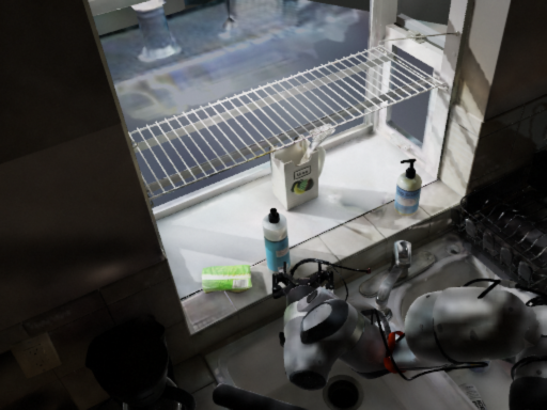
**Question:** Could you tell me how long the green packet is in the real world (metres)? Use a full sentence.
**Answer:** Physically, the green packet is about 0.13 m in length.

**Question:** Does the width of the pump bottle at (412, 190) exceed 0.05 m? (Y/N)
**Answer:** Y

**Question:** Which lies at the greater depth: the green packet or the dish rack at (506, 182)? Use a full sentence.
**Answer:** Out of the green packet and the dish rack at (506, 182), the one further from the camera is the dish rack.

